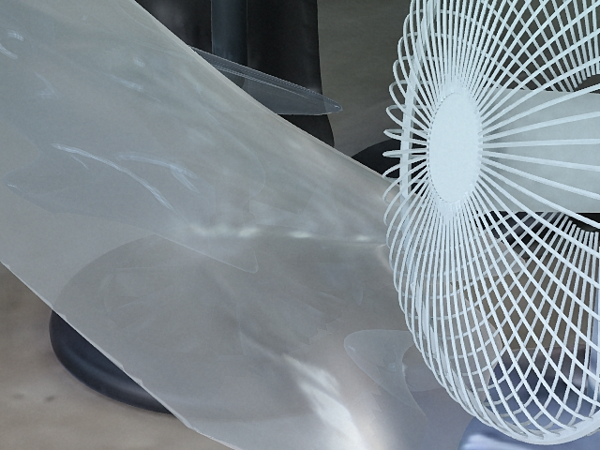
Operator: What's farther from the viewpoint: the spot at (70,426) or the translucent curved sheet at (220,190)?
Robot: The spot at (70,426) is the more distant one.
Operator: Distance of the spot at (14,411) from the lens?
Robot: 1.27 m.
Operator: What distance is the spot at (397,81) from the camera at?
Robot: It's 1.07 m away.
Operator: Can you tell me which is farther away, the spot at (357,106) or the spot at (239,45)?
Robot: The spot at (357,106) is the more distant one.
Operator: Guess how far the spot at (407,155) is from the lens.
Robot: Close to 1.16 m.
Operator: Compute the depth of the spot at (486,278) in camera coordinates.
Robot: 1.52 m, roughly.
